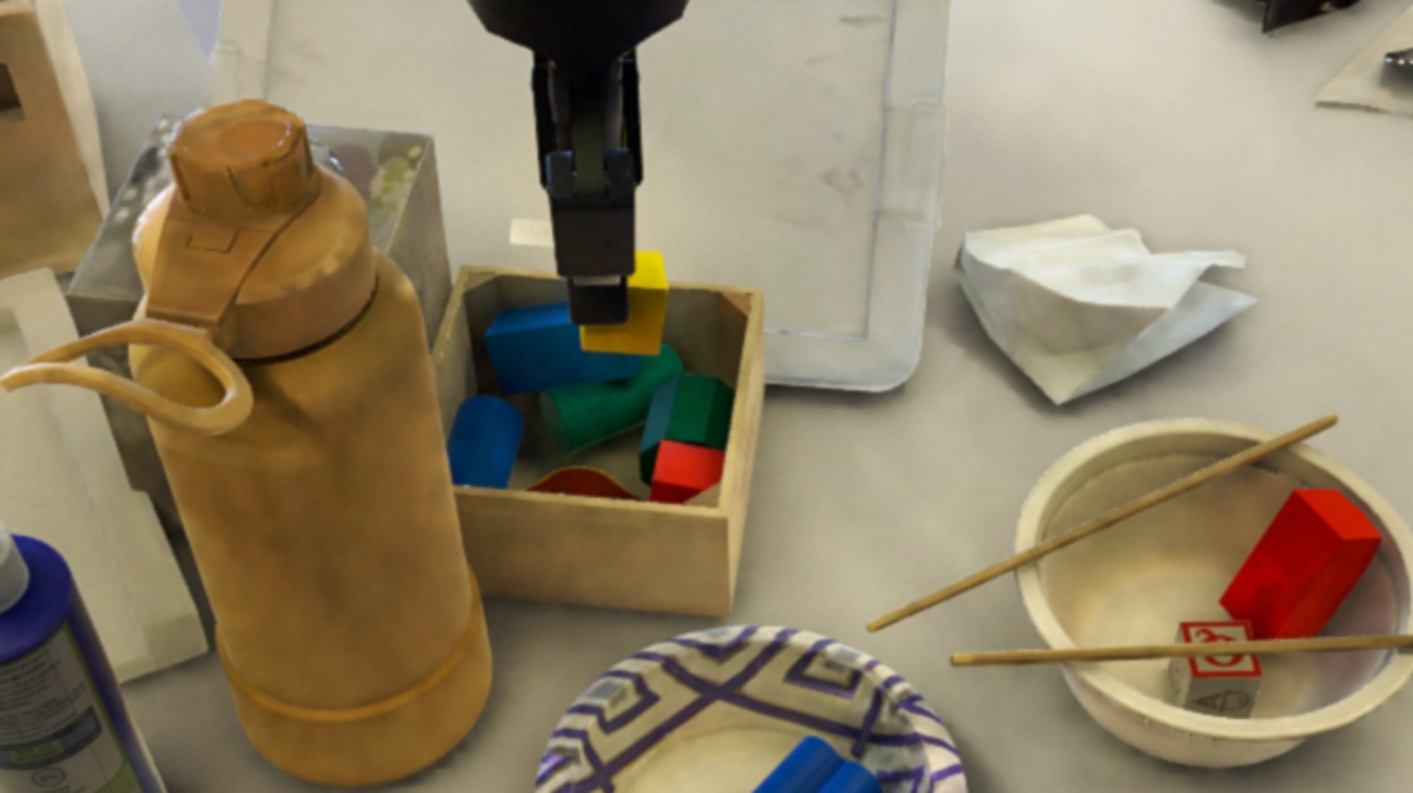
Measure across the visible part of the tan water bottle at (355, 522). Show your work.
Real size ≈ 8.7 cm
Endpoints: (198, 570), (453, 493)
Size in pixels = √((453 − 198)² + (570 − 493)²) = 266 px
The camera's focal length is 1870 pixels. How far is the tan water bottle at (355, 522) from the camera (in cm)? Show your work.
Depth = focal length × real size / size in pixels = 1870 × 8.7 / 266 = 61.2 cm
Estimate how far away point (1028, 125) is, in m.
0.979
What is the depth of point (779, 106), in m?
0.848
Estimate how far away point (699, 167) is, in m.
0.847
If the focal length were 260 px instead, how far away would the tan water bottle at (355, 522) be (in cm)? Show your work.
Depth = focal length × real size / size in pixels = 260 × 8.7 / 266 = 8.5 cm
